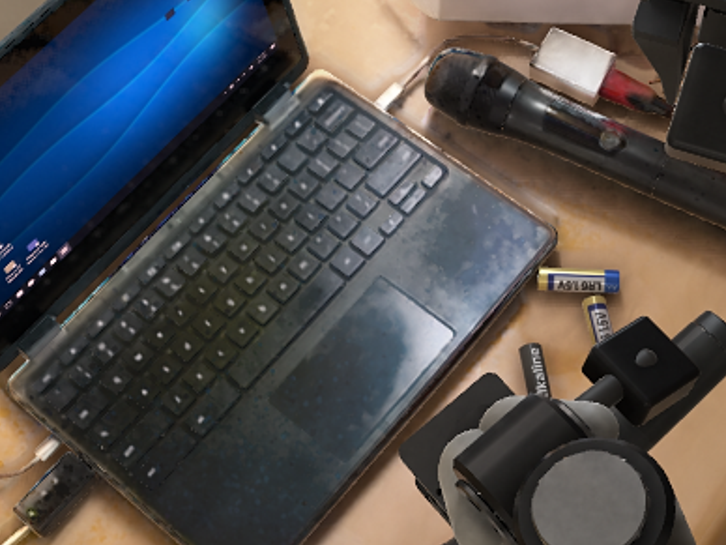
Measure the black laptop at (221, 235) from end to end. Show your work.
True size ≈ 33.1 cm
Opposite edges: (26, 17), (398, 433)
Apparent size = √((398 - 26)² + (433 - 17)²) = 558 px
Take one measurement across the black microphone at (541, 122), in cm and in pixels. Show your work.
True size ≈ 16.2 cm
Opposite edges: (430, 67), (656, 180)
Apparent size = √((656 - 430)² + (180 - 67)²) = 253 px
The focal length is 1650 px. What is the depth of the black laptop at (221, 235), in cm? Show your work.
Depth = focal length · true size / apparent size = 1650 · 33.1 / 558 = 97.9 cm
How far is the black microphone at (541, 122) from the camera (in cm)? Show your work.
Depth = focal length · true size / apparent size = 1650 · 16.2 / 253 = 105.7 cm
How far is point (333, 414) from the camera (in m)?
0.995
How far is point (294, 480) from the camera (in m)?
0.976
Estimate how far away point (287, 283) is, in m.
1.041
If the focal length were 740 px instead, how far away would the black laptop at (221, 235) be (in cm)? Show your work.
Depth = focal length · true size / apparent size = 740 · 33.1 / 558 = 43.9 cm
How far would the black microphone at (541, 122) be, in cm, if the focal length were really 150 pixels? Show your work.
Depth = focal length · true size / apparent size = 150 · 16.2 / 253 = 9.6 cm
